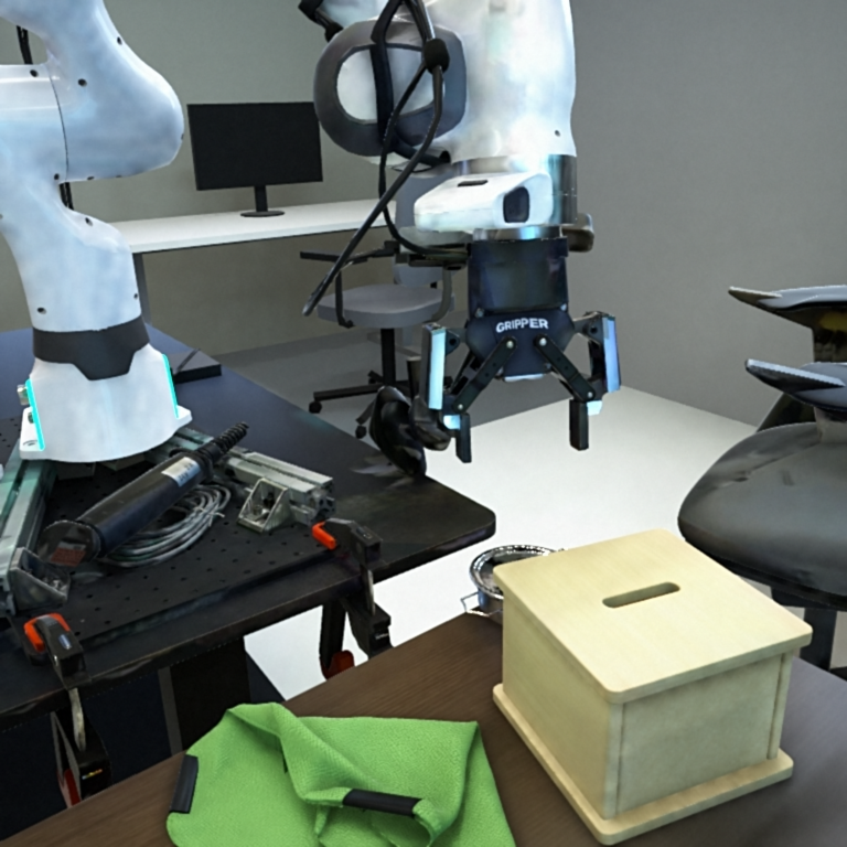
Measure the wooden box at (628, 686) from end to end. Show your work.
Physical size ≈ 20.8 cm
Endpoints: (505, 716), (806, 645)
Apparent size = √((806 - 505)² + (716 - 645)²) = 309 px
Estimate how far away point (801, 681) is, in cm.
63.7
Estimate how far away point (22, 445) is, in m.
0.913
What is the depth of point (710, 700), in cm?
50.9
